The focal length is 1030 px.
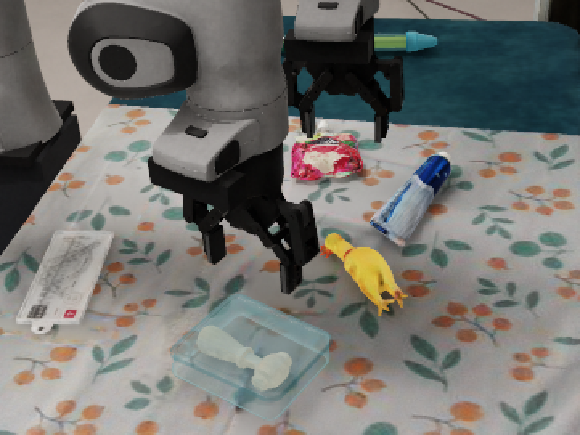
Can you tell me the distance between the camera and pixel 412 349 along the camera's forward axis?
1.101 m

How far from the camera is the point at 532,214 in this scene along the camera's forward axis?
1296 millimetres

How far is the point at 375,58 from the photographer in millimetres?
1190

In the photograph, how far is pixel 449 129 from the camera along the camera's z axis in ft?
4.857

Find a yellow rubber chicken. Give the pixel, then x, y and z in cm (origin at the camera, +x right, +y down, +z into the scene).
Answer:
(360, 260), at (8.0, 5.0, 117.7)

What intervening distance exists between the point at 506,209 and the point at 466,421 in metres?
0.377

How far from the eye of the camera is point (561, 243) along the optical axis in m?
1.243

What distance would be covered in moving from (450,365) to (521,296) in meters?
0.143

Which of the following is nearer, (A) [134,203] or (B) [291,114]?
(A) [134,203]

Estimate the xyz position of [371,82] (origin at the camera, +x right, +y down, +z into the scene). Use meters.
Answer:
(0.095, -0.156, 1.217)

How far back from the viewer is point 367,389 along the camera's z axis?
41.51 inches

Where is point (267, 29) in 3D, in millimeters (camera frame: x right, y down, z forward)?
(-19, -152, 849)

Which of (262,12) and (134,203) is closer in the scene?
(262,12)

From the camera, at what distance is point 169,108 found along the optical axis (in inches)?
62.47

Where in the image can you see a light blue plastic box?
[238,398]

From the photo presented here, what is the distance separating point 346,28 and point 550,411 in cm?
43.8

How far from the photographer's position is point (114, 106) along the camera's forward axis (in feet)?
5.236

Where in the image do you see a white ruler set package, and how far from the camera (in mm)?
[69,273], 1234 mm

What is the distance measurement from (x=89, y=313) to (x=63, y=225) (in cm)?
19.4

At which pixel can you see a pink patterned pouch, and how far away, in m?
(325, 151), 1.403 m
